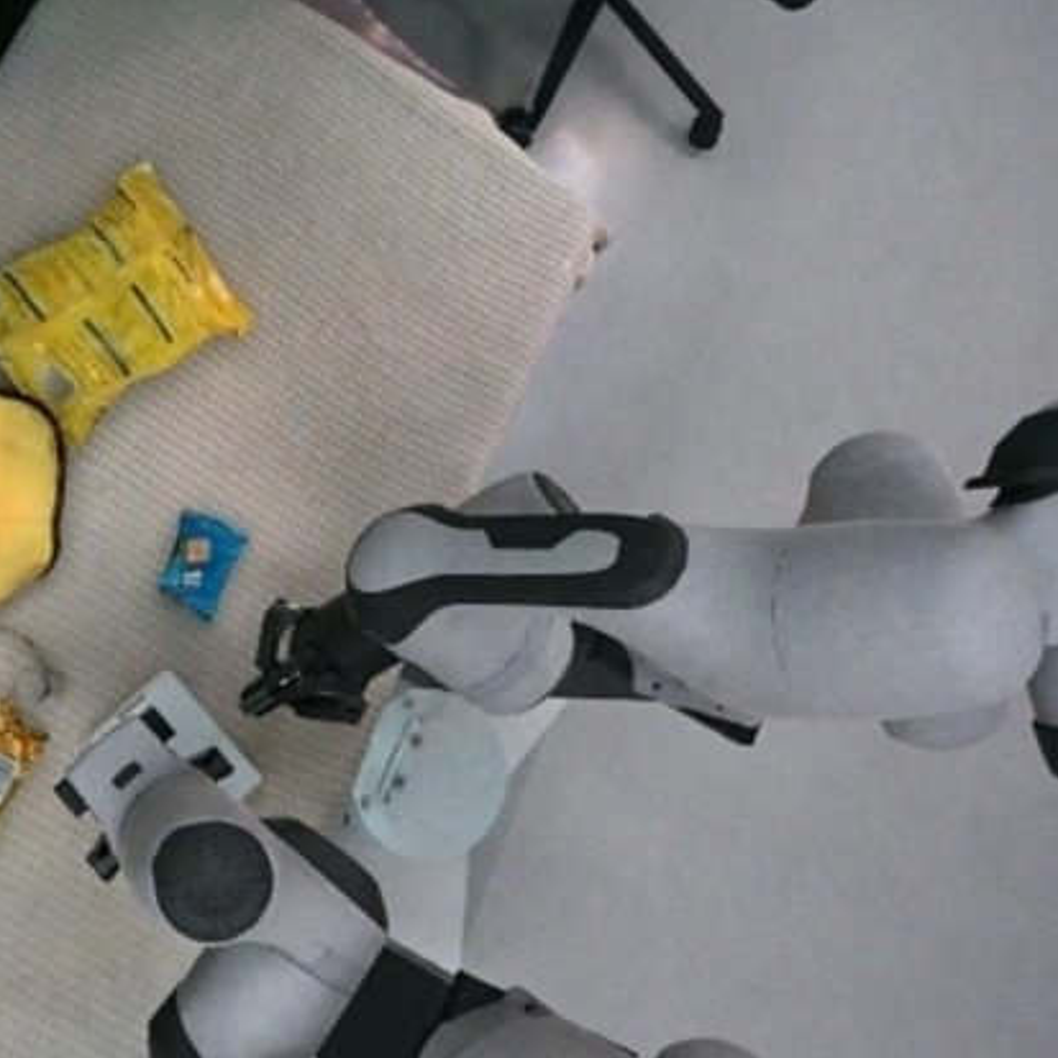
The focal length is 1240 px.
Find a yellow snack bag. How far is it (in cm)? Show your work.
Position in the image: (149, 298)
Edge pixels: (9, 373), (199, 243)
Size in pixels = sqrt((199 - 9)^2 + (373 - 243)^2) = 230 px
Real size: about 21.4 cm
Distance = focal length * real size / size in pixels = 1240 * 21.4 / 230 = 115.4 cm
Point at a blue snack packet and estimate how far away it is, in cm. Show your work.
Position in the image: (206, 552)
Edge pixels: (182, 600), (218, 520)
Size in pixels = sqrt((218 - 182)^2 + (600 - 520)^2) = 88 px
Real size: about 8.2 cm
Distance = focal length * real size / size in pixels = 1240 * 8.2 / 88 = 115.5 cm
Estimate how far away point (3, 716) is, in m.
1.05
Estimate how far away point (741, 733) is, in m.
1.29
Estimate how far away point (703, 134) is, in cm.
224.6
